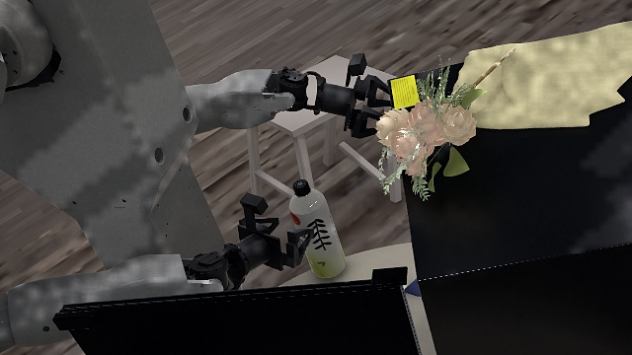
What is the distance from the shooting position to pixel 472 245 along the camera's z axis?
2.488 ft

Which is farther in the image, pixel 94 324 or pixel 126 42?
pixel 126 42

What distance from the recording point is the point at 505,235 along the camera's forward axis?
757 millimetres

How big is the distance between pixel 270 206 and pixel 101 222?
164.4cm

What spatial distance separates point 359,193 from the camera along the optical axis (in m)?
2.823

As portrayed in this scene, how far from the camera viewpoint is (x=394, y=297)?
2.466 ft

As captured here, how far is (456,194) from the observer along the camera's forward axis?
2.710 ft

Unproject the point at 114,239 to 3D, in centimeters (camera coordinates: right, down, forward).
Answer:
(-36.7, 11.2, 130.6)

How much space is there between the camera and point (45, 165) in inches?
48.16

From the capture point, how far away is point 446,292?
747 millimetres

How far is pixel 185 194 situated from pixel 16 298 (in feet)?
1.198

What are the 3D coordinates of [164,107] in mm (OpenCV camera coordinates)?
(-254, -117, 1205)

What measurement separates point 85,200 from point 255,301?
0.585 m

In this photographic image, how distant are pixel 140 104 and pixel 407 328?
1.947ft

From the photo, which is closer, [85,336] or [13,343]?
[85,336]

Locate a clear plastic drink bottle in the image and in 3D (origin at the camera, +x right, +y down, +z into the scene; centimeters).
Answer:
[310,209], at (-1.0, 6.1, 135.5)

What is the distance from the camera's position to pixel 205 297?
2.658ft

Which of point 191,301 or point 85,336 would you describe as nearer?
point 191,301
